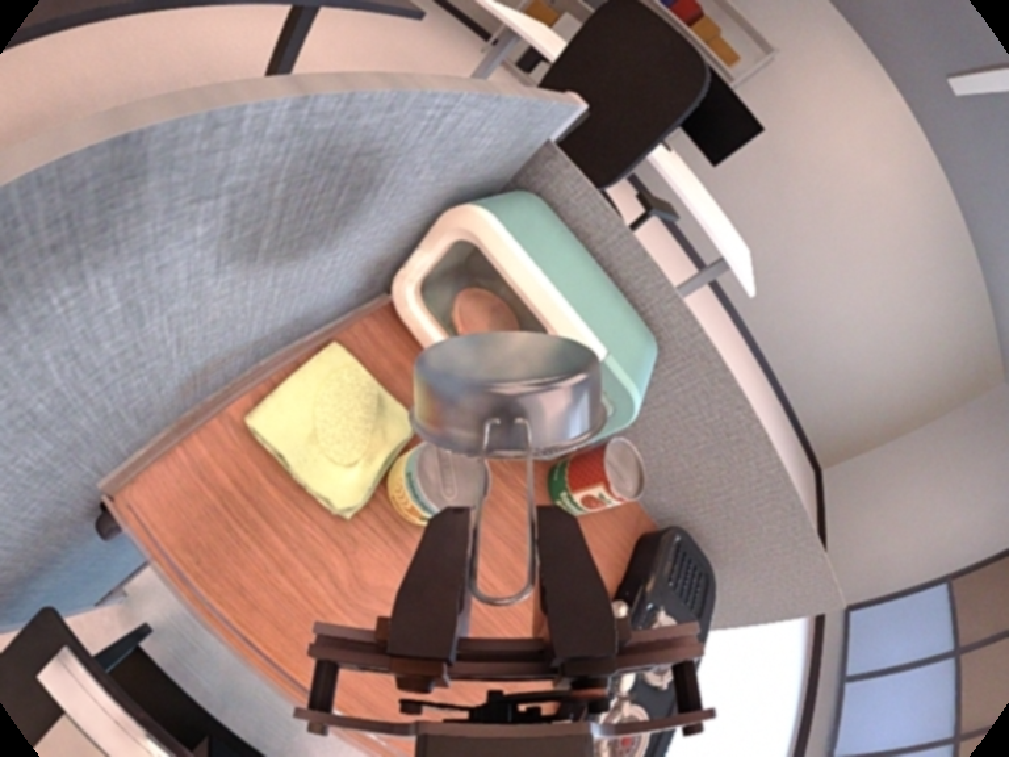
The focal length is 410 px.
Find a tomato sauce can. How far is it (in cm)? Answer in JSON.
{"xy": [583, 471], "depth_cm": 38.6}
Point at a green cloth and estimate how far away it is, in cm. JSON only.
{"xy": [344, 461], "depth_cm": 29.7}
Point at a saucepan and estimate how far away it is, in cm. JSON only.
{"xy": [519, 394], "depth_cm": 15.4}
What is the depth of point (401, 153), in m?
0.191
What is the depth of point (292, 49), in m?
0.873
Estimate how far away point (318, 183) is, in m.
0.161
